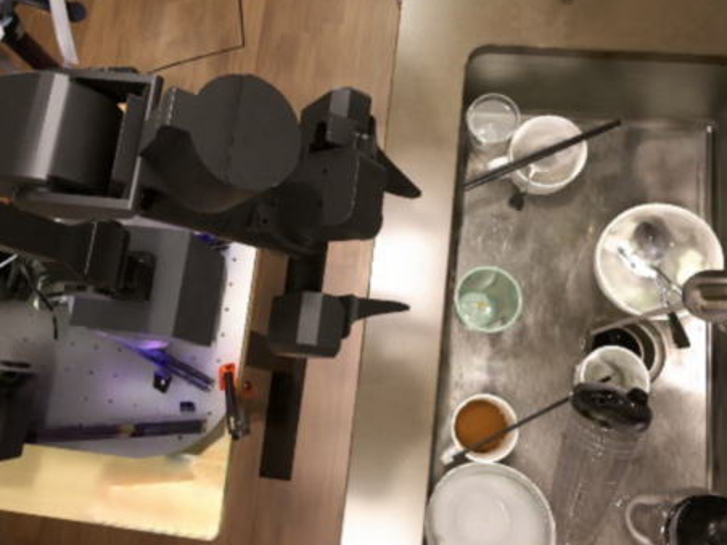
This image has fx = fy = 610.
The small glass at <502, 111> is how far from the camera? Roughly 91.4cm from the viewpoint.
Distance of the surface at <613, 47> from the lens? The camera is 79.2cm from the surface at <613, 47>.
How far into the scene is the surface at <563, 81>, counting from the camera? I'd estimate 88.0cm.
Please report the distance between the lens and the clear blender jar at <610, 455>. The camera is 73.0cm from the clear blender jar at <610, 455>.
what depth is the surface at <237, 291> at It's 95.3cm away.
